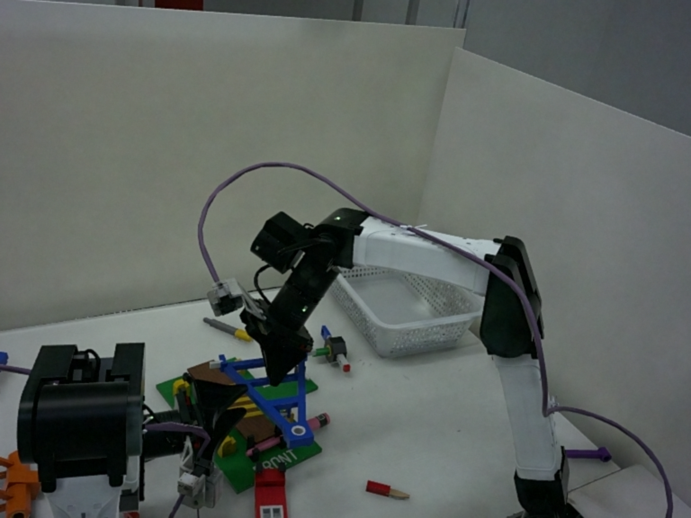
The camera's distance to the grey rod at (219, 326) comes out to 1279 mm.
The camera is separated from the black hexagonal block at (334, 343) by 1221 mm.
By my estimate, the surface at (399, 417) is 1134 mm from the camera.
The distance between the lens and the surface at (435, 362) is 1293 mm.
The purple bar at (595, 454) has a depth from the camera of 1099 mm.
Checking the trestle at (301, 431) against the surface at (551, 227), the one with less depth is the trestle at (301, 431).
Relative to the camera, the surface at (21, 263) sits at a depth of 1161 mm.
Along the camera's viewing axis, the surface at (614, 179) is 1083 mm out.
